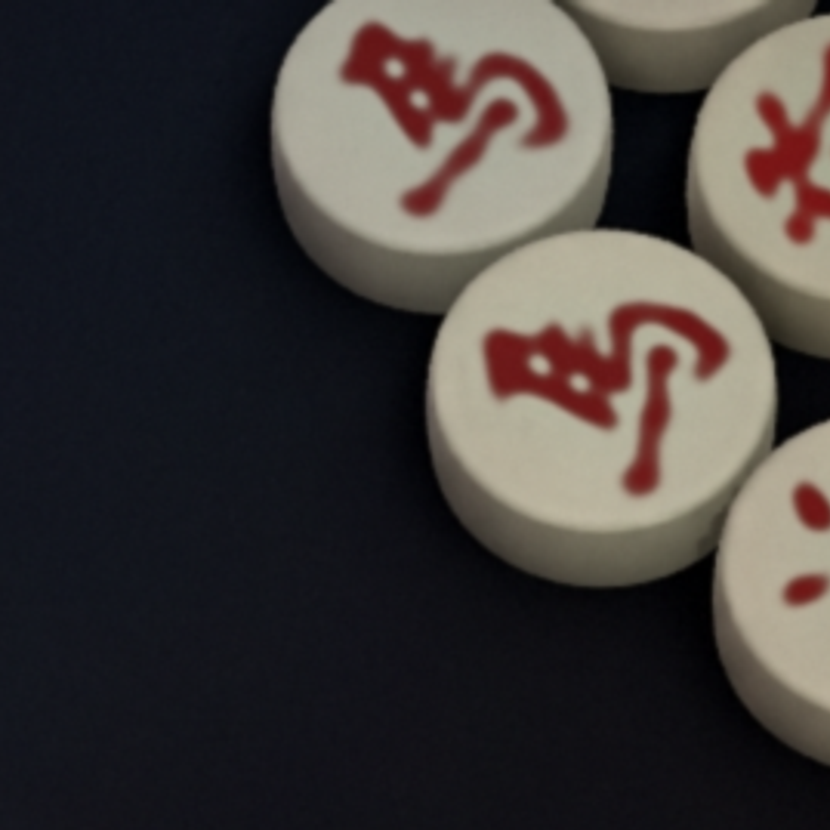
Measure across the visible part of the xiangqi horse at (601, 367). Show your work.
Physical span ≈ 2.8 cm
Endpoints: (601, 232), (601, 585)
Span in the image = 585 - 232 = 353 px
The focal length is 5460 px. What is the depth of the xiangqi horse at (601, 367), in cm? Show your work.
Depth = focal length · physical span / span in the image = 5460 · 2.8 / 353 = 43.3 cm
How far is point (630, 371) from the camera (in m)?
0.414
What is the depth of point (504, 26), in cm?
42.8
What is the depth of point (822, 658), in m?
0.403
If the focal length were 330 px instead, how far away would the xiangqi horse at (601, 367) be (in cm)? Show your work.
Depth = focal length · physical span / span in the image = 330 · 2.8 / 353 = 2.6 cm
